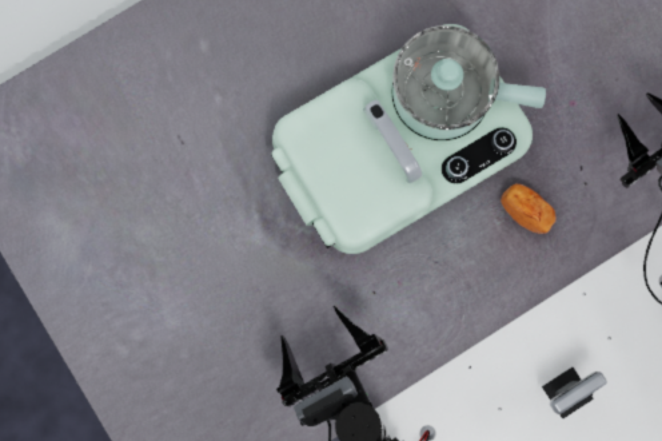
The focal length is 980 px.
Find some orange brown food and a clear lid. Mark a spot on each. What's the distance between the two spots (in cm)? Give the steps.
Orange brown food: at (530, 218), depth: about 156.1 cm
Clear lid: at (429, 90), depth: about 147.7 cm
Gap in the image plane: about 25.6 cm
Depth gap = 156.1 - 147.7 = 8.4 cm
Straight-line distance = sqrt(gap in the image plane^2 + depth gap^2) = sqrt(25.6^2 + 8.4^2) = 26.9 cm
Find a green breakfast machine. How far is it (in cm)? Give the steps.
Position in the image: (373, 162)
Edges: (357, 73), (437, 207)
Size in the image = sqrt((437 - 357)^2 + (207 - 73)^2) = 156 px
True size: about 25.1 cm
Distance from the camera = focal length * true size / size in the image = 980 * 25.1 / 156 = 157.7 cm
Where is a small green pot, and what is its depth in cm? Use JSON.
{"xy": [530, 92], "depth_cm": 151.1}
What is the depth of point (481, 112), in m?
1.481
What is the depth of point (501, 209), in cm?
160.9
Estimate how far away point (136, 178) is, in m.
1.613
